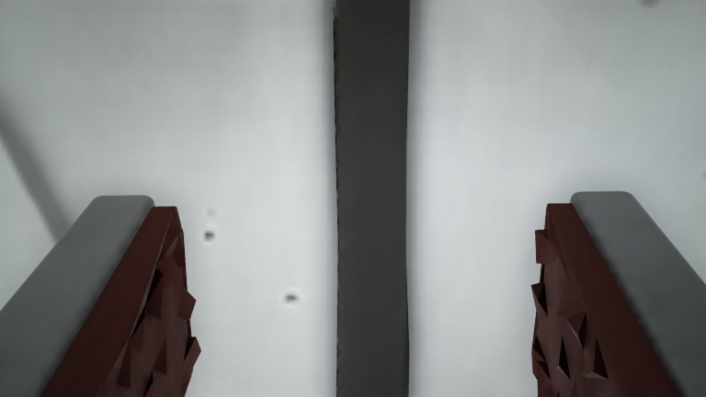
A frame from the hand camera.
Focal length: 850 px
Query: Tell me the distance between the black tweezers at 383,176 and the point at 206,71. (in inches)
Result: around 1.0 inches
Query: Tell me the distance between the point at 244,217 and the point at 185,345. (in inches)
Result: around 1.4 inches
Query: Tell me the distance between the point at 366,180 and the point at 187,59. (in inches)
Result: around 1.0 inches
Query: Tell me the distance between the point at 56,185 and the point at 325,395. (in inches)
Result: around 1.9 inches
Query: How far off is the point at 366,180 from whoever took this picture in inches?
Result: around 4.0 inches
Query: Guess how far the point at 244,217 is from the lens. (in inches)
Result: around 4.3 inches
